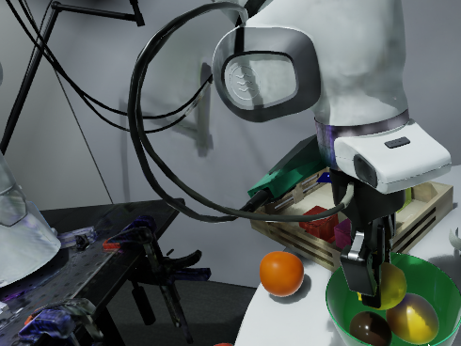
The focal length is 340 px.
- If I'm looking through this camera, how far away is the yellow fruit at (402, 322)?
[a] 0.40 metres [b] 0.21 metres
- a
- The orange ball at (285, 266) and the lemon: which one is nearer to the camera?
[a] the lemon [b] the orange ball
- a
- Not the length, the width: how wide is the orange ball at (285, 266)?
[a] 0.03 metres [b] 0.07 metres [c] 0.01 metres [d] 0.02 metres
- b
